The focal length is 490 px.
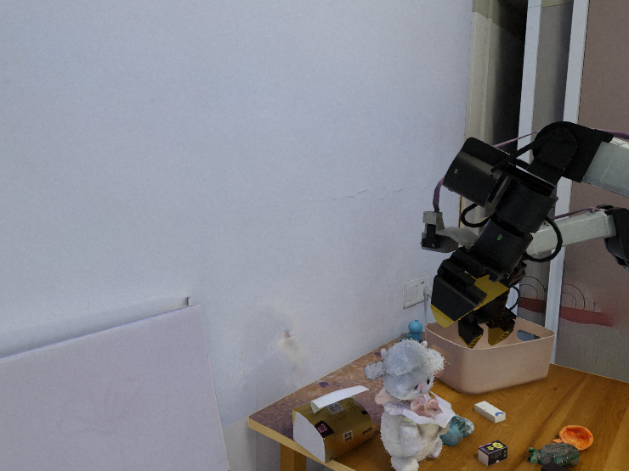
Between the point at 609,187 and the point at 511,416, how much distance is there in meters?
0.63

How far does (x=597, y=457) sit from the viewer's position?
84.6cm

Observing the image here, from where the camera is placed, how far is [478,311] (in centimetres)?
109.0

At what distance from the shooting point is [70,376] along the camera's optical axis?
0.65 metres

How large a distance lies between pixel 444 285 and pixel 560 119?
1.20 metres

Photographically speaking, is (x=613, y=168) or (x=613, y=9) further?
(x=613, y=9)

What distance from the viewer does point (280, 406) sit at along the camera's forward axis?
1.02m

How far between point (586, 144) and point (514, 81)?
5.148 ft

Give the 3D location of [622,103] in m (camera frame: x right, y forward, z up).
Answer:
(0.883, 1.382, 0.377)

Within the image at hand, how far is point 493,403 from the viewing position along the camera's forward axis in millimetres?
1039

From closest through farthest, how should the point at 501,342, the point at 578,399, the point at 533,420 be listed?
1. the point at 533,420
2. the point at 578,399
3. the point at 501,342

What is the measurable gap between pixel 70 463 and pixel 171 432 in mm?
148

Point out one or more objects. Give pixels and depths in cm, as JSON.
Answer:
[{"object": "gold tissue pack", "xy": [322, 428], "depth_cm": 83.1}, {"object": "fluffy plush toy", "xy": [413, 411], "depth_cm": 76.6}]

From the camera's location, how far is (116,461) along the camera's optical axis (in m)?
0.67

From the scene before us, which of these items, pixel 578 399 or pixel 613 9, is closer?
pixel 578 399

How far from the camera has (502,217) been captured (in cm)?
58.1

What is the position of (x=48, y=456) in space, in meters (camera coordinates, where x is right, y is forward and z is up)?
(-0.329, 0.610, -0.274)

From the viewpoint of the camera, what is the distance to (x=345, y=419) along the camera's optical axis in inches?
34.29
